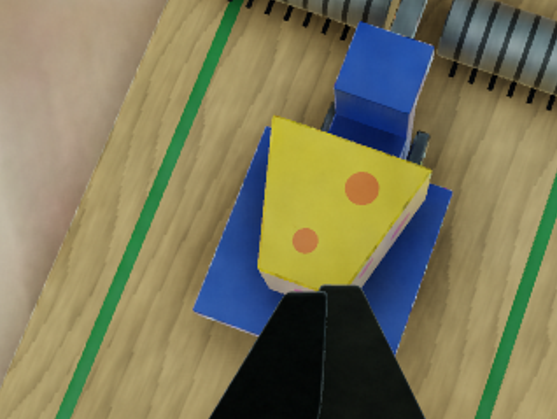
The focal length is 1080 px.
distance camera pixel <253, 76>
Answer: 0.159 m
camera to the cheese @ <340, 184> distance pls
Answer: 0.125 m
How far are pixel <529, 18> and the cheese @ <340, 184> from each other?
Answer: 0.044 m
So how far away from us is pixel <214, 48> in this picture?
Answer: 0.161 m
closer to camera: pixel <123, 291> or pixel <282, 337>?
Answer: pixel <282, 337>
